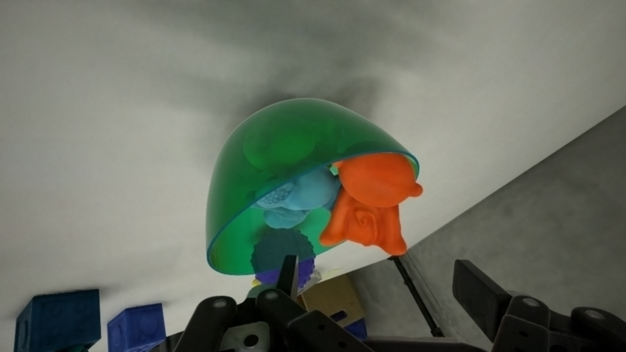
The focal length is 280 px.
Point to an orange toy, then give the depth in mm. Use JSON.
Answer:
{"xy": [358, 216], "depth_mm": 196}

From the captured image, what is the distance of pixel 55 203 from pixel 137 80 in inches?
4.57

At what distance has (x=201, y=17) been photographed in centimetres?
13.3

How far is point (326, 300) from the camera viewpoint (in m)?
1.248

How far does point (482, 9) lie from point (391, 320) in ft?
4.800

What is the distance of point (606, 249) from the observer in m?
0.690

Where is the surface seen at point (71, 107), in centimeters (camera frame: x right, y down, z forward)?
(-12.3, -3.5, 14.2)

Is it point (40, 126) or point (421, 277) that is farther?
point (421, 277)

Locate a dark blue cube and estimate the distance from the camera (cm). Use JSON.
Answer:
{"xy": [39, 319], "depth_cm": 26.3}

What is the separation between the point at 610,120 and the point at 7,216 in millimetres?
1058

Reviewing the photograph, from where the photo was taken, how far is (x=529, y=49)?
279 mm

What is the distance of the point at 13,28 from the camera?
10.9 cm

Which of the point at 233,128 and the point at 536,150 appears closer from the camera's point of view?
the point at 233,128

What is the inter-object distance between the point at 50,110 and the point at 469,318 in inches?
46.58

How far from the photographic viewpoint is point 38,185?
0.172 m

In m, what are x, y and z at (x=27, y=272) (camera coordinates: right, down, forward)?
(-0.244, 0.083, 0.238)

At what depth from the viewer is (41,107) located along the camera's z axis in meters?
0.137

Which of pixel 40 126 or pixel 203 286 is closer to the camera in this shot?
pixel 40 126

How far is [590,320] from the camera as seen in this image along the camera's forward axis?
0.096 m
